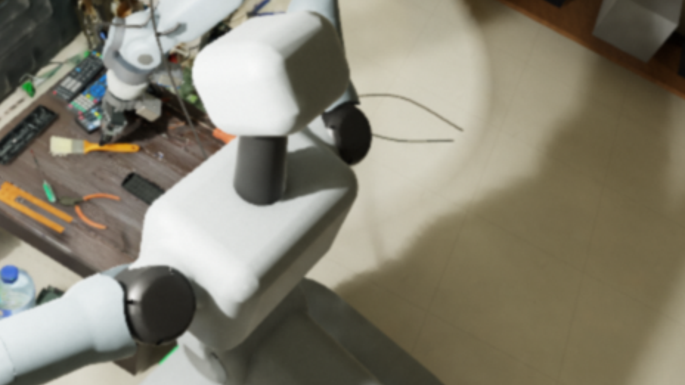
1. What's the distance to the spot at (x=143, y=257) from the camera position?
about 1.01 m
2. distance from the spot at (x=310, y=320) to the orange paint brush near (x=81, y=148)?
about 0.62 m
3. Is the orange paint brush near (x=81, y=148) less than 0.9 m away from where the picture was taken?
no
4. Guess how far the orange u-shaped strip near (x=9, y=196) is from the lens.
about 1.48 m
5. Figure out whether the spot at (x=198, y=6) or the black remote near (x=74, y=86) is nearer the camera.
the spot at (x=198, y=6)
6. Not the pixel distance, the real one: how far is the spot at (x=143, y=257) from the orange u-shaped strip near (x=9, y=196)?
about 0.61 m
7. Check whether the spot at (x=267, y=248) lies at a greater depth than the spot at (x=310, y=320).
no
